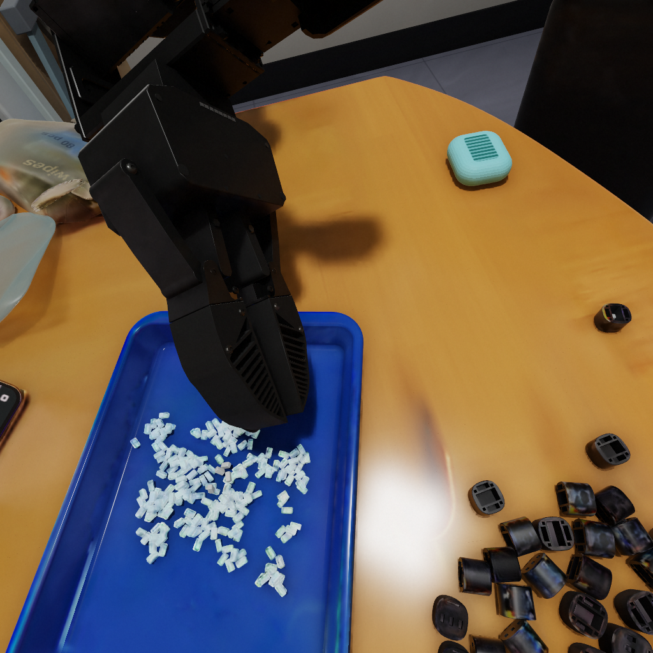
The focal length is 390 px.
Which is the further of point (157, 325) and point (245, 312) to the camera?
point (157, 325)

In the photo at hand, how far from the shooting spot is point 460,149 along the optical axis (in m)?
0.33

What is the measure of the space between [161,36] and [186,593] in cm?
33.3

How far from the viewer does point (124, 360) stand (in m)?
0.26

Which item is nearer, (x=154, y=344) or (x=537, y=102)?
(x=154, y=344)

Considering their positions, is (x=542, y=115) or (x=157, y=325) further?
(x=542, y=115)

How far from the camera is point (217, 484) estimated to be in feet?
0.77

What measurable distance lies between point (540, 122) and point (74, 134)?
477mm

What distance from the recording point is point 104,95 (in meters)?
0.20

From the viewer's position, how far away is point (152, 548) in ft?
0.71

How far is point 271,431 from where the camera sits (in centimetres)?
24.6

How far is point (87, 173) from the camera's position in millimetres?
177

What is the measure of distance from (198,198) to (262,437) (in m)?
0.15

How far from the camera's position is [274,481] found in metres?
0.23

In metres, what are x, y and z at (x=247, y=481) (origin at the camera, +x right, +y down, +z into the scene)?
(-0.047, 0.093, 0.232)

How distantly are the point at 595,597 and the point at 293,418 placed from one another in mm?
174

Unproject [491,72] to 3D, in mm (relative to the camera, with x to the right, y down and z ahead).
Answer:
(707, -1085, 1663)
